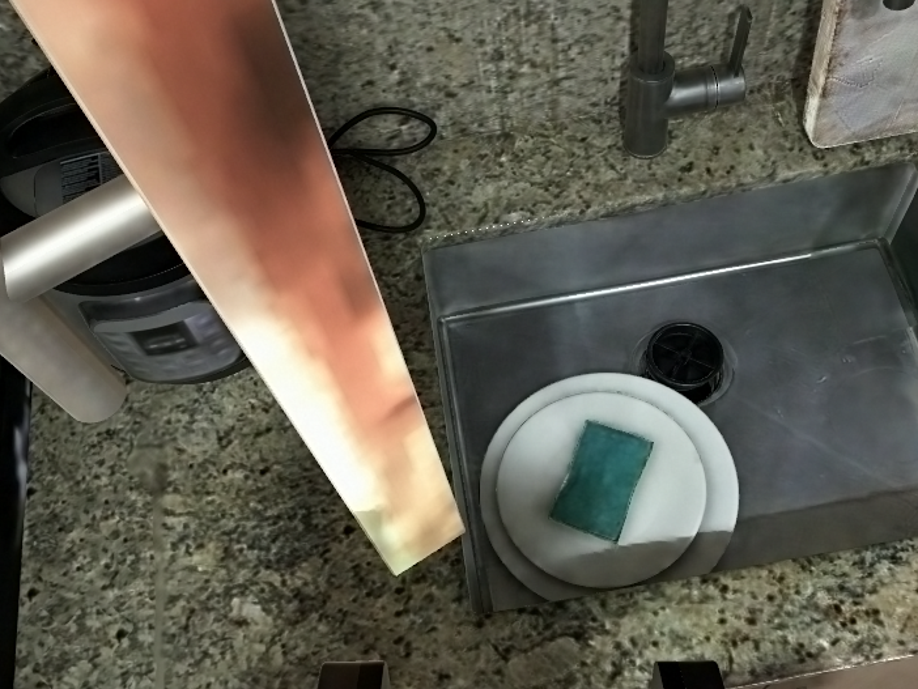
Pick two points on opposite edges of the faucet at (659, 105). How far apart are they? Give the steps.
Physical size ≈ 8.9 cm
Edges: (626, 103), (713, 109)
Size in pixels = √((713 - 626)² + (109 - 103)²) = 87 px
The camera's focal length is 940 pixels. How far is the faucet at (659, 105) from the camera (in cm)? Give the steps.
Distance = focal length × physical size / size in pixels = 940 × 8.9 / 87 = 96.2 cm
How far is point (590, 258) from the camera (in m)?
1.046
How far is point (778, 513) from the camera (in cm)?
97.8
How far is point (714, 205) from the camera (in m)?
1.002
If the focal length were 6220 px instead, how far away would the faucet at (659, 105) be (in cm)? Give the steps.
Distance = focal length × physical size / size in pixels = 6220 × 8.9 / 87 = 636.3 cm
